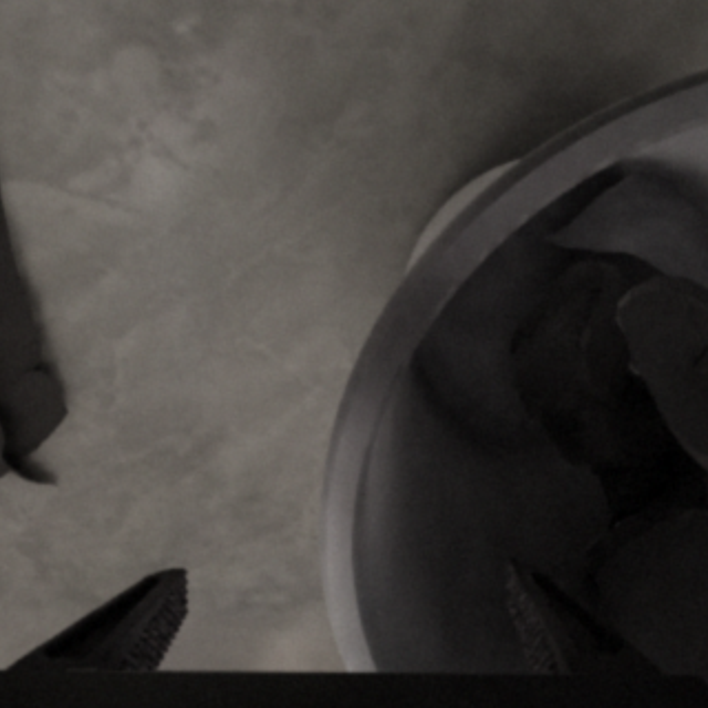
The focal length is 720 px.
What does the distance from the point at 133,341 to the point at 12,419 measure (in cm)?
8.7

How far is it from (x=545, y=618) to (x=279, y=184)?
0.984ft

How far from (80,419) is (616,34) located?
0.369 metres

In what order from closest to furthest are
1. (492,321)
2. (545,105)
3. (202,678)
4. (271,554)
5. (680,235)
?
(202,678)
(680,235)
(545,105)
(492,321)
(271,554)

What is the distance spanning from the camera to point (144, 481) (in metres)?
0.452

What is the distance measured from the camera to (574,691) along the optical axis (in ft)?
0.300

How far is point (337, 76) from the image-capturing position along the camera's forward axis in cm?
37.2

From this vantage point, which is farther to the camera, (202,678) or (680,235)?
(680,235)

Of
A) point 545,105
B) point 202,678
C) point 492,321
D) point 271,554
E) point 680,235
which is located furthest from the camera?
point 271,554

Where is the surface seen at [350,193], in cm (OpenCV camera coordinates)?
(-0.1, -8.7, 39.1)

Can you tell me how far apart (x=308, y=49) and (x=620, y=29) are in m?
0.160

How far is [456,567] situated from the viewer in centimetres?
28.7

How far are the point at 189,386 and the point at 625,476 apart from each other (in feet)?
0.822

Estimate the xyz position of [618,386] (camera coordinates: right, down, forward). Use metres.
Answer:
(0.110, 0.013, 0.294)

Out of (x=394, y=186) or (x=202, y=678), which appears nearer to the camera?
(x=202, y=678)

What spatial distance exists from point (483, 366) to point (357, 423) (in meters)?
0.253

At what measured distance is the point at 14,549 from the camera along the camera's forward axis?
47.1cm

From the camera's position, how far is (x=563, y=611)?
15.0cm

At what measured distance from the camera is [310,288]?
1.340ft

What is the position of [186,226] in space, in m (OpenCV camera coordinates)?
(-0.092, -0.070, 0.401)

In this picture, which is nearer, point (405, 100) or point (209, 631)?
point (405, 100)

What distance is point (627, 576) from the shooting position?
31.9 centimetres

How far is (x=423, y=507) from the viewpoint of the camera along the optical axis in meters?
0.296
